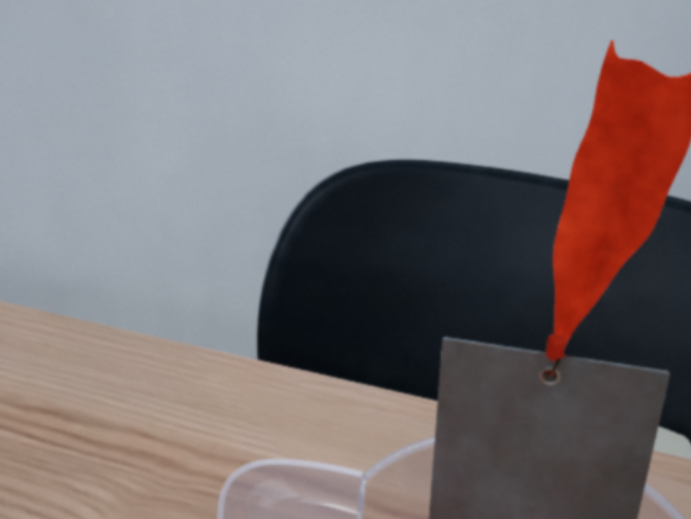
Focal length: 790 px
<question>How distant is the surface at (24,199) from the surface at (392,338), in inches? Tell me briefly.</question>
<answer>Just about 26.9 inches.</answer>
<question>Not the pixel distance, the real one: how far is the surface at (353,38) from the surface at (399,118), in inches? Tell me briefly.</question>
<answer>roughly 5.2 inches</answer>
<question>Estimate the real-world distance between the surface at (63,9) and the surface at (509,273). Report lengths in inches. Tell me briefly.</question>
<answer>Close to 26.9 inches.</answer>
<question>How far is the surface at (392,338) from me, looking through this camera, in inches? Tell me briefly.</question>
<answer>20.0 inches or so.</answer>
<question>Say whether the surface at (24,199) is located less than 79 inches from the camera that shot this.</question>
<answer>yep</answer>
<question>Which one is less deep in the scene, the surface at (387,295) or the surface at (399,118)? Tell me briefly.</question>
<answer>The surface at (387,295), I think.</answer>
